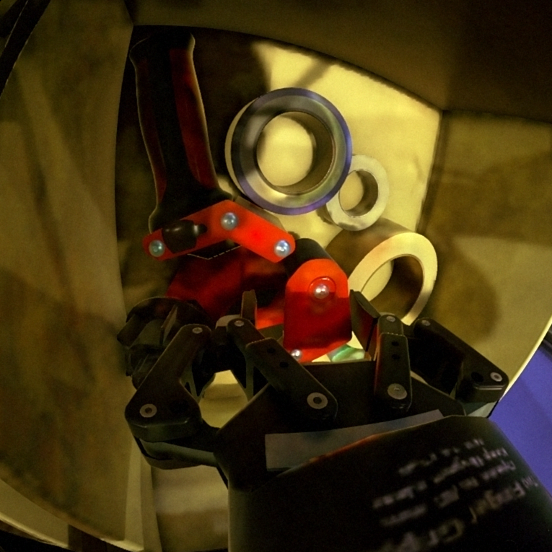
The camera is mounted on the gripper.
### Of the spot at (279, 182) and the spot at (178, 40), which sits deeper in the scene?
The spot at (279, 182).

### Find out if the spot at (432, 43) is farther than 60 millimetres from the camera
Reply YES or NO.
YES.

### Estimate the distance between the camera and the spot at (451, 453). Don't use digits.
Thirty millimetres.

